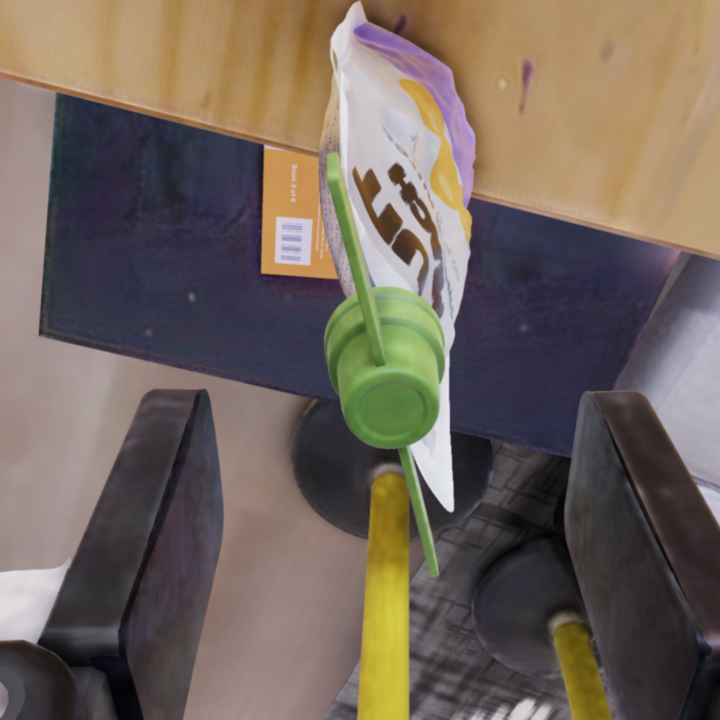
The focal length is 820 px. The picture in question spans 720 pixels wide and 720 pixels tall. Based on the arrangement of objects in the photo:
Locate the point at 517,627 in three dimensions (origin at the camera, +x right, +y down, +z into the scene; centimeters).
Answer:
(29.7, 50.4, 153.7)

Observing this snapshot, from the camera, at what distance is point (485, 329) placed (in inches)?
33.23

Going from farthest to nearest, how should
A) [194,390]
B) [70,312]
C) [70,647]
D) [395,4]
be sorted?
1. [70,312]
2. [395,4]
3. [194,390]
4. [70,647]

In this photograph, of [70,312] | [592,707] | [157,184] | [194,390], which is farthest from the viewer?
[592,707]

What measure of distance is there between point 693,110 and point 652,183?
0.02 meters

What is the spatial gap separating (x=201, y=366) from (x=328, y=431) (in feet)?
1.64

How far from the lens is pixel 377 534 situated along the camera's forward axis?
4.015 feet

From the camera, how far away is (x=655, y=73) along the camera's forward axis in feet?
0.69

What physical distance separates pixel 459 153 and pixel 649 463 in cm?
13.1

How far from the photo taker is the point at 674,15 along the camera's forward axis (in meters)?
0.20

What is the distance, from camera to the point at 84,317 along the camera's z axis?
0.85 m

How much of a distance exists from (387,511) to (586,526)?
3.905 feet

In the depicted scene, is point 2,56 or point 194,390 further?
point 2,56

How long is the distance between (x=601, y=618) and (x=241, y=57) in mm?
172

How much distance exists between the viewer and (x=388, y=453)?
1.34 m

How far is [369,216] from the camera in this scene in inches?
5.16

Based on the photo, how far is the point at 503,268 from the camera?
811mm

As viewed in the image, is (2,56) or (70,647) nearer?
(70,647)

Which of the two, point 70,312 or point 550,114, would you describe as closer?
point 550,114

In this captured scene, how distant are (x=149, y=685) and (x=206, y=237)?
0.76 m

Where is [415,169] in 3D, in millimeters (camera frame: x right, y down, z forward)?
(11, -36, 155)

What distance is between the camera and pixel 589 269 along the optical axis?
809mm

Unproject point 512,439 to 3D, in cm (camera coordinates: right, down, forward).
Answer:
(17.0, 8.8, 90.9)
